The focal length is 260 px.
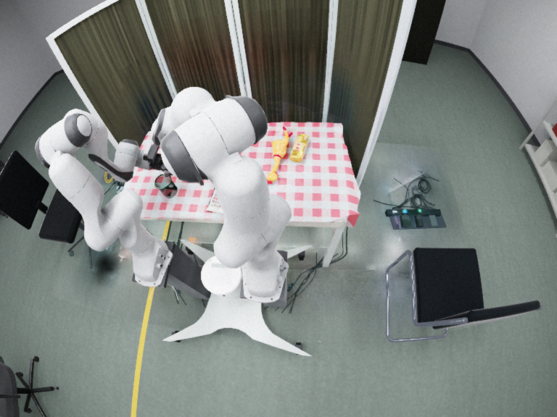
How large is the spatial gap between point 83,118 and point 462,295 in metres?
1.80

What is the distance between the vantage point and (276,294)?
960 mm

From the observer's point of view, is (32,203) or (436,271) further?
(32,203)

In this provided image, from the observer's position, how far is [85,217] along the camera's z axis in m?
0.66

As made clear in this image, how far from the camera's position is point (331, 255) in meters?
1.55

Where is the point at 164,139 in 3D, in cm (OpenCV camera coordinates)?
(-20.3, -12.4, 42.9)

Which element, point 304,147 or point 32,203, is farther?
point 32,203

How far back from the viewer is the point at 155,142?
0.76 m

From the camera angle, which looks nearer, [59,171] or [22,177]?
[59,171]

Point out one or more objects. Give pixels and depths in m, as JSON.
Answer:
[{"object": "orange rubber chicken", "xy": [278, 150], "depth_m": 1.255}, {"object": "dark cylindrical container", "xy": [170, 187], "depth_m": 1.175}, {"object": "yellow wrapped snack pack", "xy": [299, 146], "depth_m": 1.279}]

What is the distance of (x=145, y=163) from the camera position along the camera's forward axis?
40.85 inches

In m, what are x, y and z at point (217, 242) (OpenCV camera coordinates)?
(-0.160, 0.089, 0.678)

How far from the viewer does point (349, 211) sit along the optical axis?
1140mm

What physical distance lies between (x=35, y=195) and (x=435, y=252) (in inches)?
109.69

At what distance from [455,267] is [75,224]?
2.45 metres

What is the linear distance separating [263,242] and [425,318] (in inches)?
38.82

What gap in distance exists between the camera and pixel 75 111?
619mm

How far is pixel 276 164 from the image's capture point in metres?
1.25
